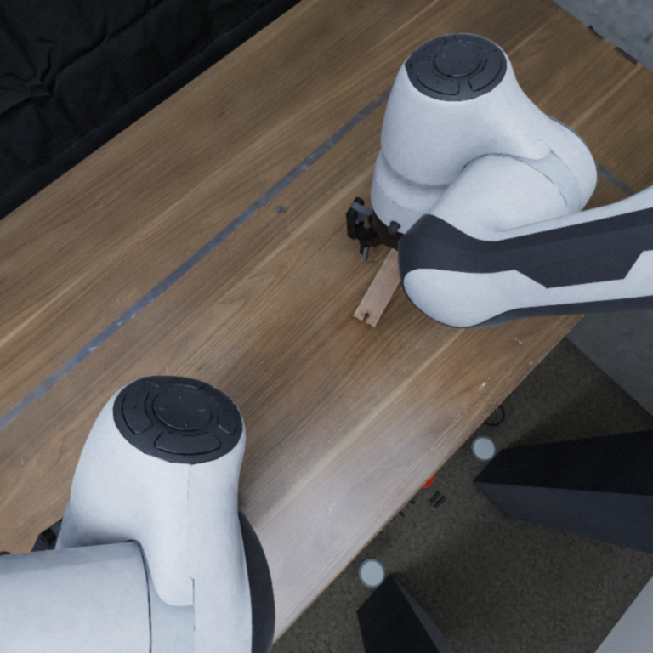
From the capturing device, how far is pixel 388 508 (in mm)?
654

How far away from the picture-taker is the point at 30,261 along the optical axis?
0.756 m

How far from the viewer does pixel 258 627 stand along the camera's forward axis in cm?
24.0

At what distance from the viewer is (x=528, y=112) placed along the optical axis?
353 mm

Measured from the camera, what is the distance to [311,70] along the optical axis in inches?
33.74

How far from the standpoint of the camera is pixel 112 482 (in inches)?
9.71

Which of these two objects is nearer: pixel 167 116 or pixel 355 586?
pixel 167 116

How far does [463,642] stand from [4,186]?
1554mm

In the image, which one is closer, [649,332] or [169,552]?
[169,552]

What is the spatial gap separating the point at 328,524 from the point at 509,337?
36.9 centimetres

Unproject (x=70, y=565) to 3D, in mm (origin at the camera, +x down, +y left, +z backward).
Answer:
(109, 116, -223)

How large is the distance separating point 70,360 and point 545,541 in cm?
138.3

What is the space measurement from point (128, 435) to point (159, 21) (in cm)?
84.2

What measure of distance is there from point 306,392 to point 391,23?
684 mm

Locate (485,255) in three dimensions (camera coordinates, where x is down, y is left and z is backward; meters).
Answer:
(-0.045, -0.101, -0.313)

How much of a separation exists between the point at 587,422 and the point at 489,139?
1445 millimetres

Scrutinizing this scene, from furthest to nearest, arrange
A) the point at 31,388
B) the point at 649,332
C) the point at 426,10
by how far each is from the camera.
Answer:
1. the point at 649,332
2. the point at 426,10
3. the point at 31,388

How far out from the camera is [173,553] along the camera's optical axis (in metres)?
0.229

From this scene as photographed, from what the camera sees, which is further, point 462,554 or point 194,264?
point 462,554

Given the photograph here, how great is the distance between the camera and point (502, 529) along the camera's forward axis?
145.6 centimetres

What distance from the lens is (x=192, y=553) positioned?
23.3cm

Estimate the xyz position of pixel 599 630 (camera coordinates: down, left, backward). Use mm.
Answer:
(855, -769, -1381)

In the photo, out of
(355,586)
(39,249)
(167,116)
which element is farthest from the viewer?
(355,586)
